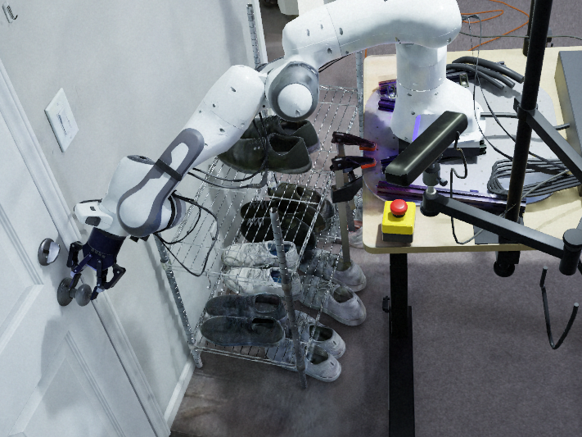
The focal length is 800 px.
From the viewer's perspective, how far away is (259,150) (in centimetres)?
259.4

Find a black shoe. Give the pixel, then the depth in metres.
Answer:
(293, 153), 2.565 metres

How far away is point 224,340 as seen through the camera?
8.794 ft

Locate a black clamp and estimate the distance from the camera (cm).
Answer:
(340,192), 192.6 cm

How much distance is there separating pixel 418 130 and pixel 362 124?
3.789 feet

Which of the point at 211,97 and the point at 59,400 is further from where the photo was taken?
the point at 59,400

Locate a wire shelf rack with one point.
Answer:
[277,225]

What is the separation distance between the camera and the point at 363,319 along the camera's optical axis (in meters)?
2.884

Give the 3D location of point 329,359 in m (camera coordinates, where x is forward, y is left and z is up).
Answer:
(2.711, -0.132, -0.481)

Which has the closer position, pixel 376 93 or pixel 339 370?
pixel 376 93

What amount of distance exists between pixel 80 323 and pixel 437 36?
1.104 meters

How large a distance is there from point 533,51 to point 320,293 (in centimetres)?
169.1

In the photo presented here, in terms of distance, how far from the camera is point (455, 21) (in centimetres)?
156.7

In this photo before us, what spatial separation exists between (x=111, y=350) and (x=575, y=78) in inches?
54.51

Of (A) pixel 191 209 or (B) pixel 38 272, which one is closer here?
(B) pixel 38 272

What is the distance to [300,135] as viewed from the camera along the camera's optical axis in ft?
8.621

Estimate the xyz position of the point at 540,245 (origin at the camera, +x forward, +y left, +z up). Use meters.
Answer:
(1.171, -0.371, -0.040)

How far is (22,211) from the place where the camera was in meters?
1.710

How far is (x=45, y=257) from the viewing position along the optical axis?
5.892ft

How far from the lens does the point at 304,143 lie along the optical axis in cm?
257.3
